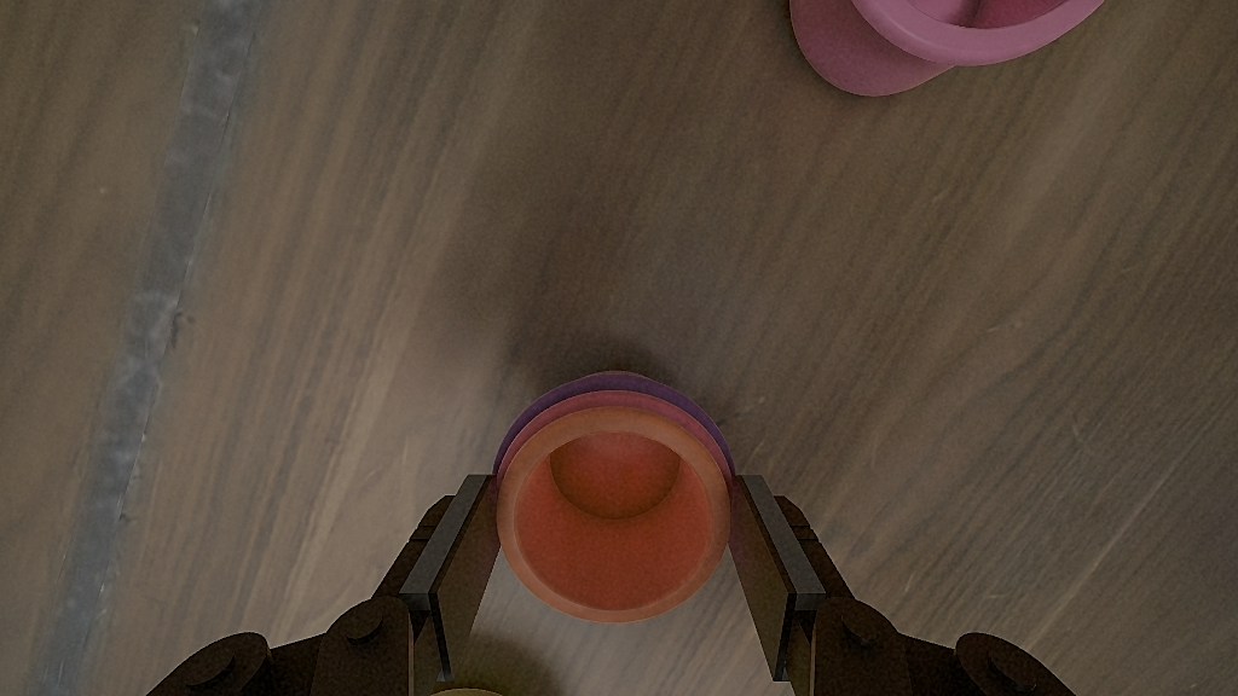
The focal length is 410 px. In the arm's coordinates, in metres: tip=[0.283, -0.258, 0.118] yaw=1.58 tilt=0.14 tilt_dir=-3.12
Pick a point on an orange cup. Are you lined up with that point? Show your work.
Orange cup: at (654, 544)
Where the gripper would land: (615, 457)
Offset right in the image ≈ 0.012 m
Offset up in the image ≈ -0.021 m
Image right, in the arm's axes = (cos(yaw), sin(yaw)) = (cos(1.58), sin(1.58)) = (-0.009, 1.000)
Image up, in the arm's axes = (-sin(yaw), cos(yaw)) = (-1.000, -0.009)
Move = offset right × image right + offset up × image up = 0.012 × (-0.009, 1.000) + (-0.021) × (-1.000, -0.009) = (0.021, 0.012) m
New position = tip + move = (0.283, -0.258) + (0.021, 0.012) = (0.304, -0.246) m
Length of the move = √(0.021² + 0.012²) = 0.024 m
Lined up (within 0.02 m)? 0.024 ≥ 0.02, so no
